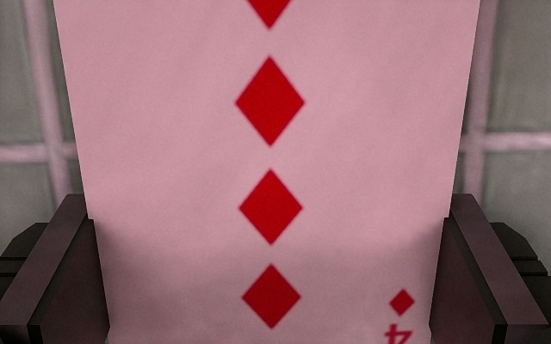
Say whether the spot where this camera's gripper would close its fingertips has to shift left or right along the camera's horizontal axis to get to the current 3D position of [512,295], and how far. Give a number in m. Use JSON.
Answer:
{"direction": "right", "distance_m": 0.032}

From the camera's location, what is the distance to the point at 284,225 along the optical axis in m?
0.10

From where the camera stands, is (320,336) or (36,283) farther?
(320,336)

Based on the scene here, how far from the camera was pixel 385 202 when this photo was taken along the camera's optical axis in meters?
0.10

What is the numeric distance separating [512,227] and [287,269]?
0.156ft

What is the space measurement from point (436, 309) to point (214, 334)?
0.04 meters

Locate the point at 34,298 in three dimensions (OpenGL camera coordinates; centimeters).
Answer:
(-3.1, -1.6, -8.3)

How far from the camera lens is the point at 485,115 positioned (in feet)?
0.37

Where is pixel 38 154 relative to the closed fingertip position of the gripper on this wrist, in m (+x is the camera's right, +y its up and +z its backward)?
(-0.042, 0.017, -0.003)

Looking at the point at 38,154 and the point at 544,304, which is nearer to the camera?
the point at 544,304

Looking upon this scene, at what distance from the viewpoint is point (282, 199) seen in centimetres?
9.8

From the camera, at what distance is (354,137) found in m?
0.09

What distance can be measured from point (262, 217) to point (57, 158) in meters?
0.04

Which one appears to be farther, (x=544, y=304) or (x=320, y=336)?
(x=320, y=336)

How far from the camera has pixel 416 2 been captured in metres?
0.09

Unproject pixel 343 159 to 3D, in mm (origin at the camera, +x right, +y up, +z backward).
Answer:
(10, 2, -95)

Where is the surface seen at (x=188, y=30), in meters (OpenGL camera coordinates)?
(-0.012, 0.019, -0.086)

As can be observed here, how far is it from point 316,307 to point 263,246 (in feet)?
0.05

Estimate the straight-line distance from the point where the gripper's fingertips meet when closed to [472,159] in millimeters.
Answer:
40

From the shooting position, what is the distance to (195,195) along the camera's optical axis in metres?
0.10

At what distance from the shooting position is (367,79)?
0.09 metres

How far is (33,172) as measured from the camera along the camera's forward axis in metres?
0.12
